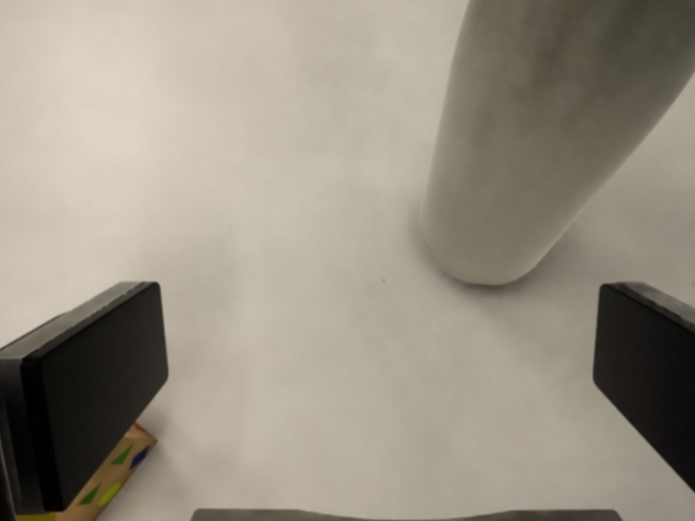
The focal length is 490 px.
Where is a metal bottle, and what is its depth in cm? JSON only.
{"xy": [578, 20], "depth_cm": 11.4}
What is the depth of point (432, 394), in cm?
24.3
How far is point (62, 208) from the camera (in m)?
0.289
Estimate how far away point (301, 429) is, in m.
0.237
